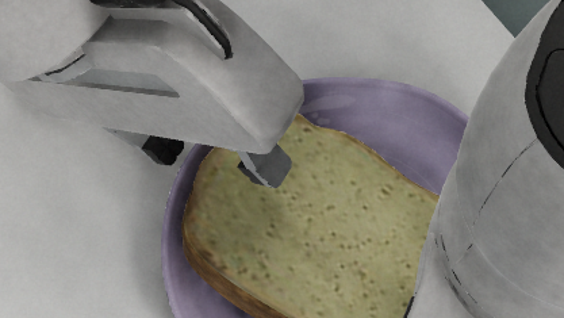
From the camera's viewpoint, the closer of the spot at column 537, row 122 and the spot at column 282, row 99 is the spot at column 537, row 122.
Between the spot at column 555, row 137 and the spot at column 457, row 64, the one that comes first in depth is the spot at column 555, row 137.
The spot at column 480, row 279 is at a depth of 369 millimetres.
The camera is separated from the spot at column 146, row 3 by 408 millimetres.
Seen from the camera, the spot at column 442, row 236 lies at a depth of 385 millimetres.
